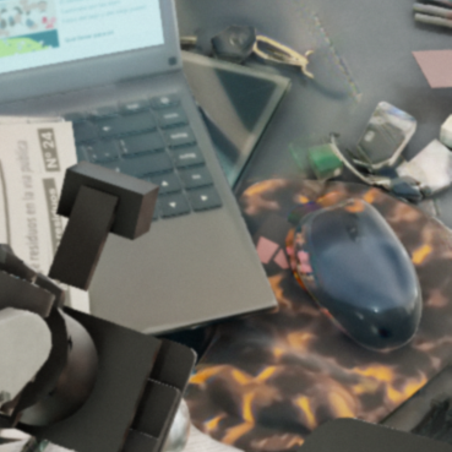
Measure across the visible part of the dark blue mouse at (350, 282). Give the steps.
True size ≈ 6.1 cm
Opposite edges: (318, 304), (404, 247)
Size in pixels = √((404 - 318)² + (304 - 247)²) = 103 px
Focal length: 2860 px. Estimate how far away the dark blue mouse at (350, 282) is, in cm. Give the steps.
Distance = focal length · true size / size in pixels = 2860 · 6.1 / 103 = 169.4 cm
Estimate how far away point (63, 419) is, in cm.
138.9
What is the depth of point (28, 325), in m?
1.248
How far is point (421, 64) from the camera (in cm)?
177.7
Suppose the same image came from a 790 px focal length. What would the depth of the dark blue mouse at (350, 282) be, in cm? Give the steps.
Distance = focal length · true size / size in pixels = 790 · 6.1 / 103 = 46.8 cm
